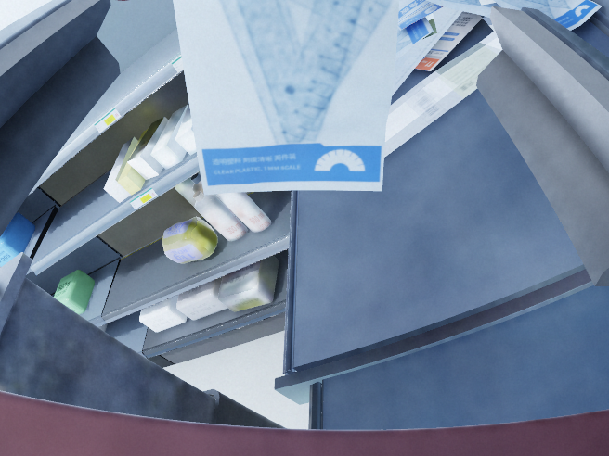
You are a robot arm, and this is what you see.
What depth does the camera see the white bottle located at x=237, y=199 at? 1.44 m
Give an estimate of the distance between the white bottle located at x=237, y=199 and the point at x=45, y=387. 1.04 m
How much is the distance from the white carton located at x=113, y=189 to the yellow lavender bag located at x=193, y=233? 0.31 m
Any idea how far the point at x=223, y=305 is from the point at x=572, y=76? 1.73 m
